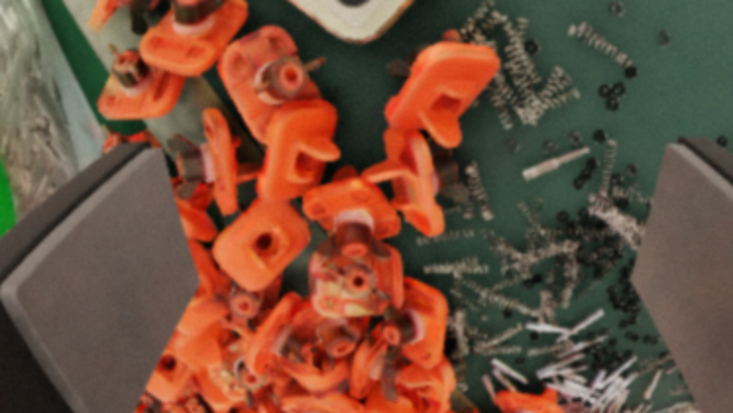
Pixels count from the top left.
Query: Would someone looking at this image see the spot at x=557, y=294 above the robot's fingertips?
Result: no
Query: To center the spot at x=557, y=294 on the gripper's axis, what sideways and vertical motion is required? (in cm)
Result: 6.0 cm to the right / 8.7 cm down
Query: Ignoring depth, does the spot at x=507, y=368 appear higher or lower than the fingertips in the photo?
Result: lower
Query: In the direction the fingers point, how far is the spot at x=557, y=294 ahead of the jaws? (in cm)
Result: approximately 8.3 cm
